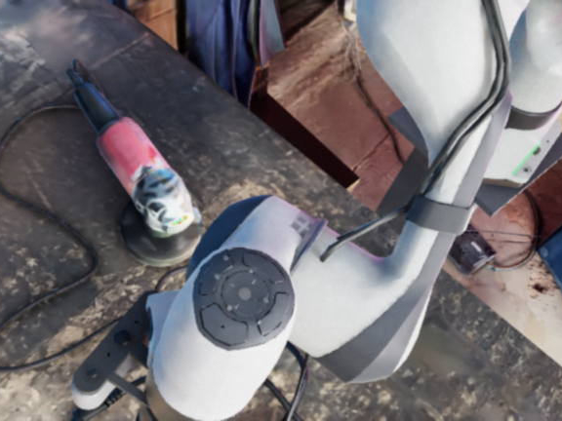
range the dark rectangular block at (468, 244) to the angle grinder at (161, 213)	143.9 cm
range the spot at pixel (170, 145) to the spot at pixel (294, 123)	70.5 cm
range the spot at pixel (89, 28) to the spot at pixel (313, 399)	69.7 cm
range the spot at pixel (346, 300) to the spot at pixel (56, 261)	50.8 cm
the dark rectangular block at (468, 244) depth	207.7 cm
